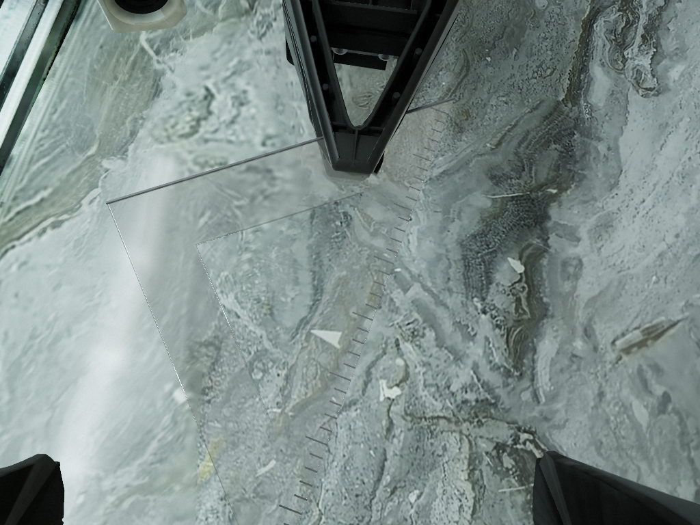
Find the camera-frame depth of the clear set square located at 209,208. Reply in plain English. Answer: Looking through the camera, the clear set square located at 209,208 is about 6.8 inches away.
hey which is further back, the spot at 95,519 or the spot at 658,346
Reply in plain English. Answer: Between the spot at 95,519 and the spot at 658,346, the object deeper in the scene is the spot at 658,346.
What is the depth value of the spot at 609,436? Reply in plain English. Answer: Along the camera's viewing axis, the spot at 609,436 is 12.5 inches out.
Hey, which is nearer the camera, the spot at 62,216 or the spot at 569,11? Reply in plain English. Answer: For the spot at 62,216 versus the spot at 569,11, closer to the camera is the spot at 62,216.
